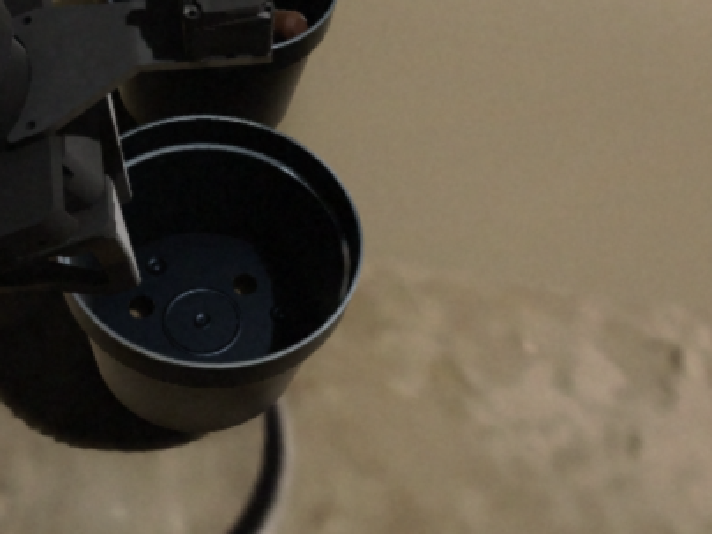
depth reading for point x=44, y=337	54.2cm
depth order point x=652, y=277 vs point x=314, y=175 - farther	point x=652, y=277
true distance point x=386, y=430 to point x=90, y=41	31.4cm
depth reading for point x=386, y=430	55.0cm
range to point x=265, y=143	52.2cm
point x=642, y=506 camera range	55.4cm
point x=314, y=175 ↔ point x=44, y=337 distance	16.8cm
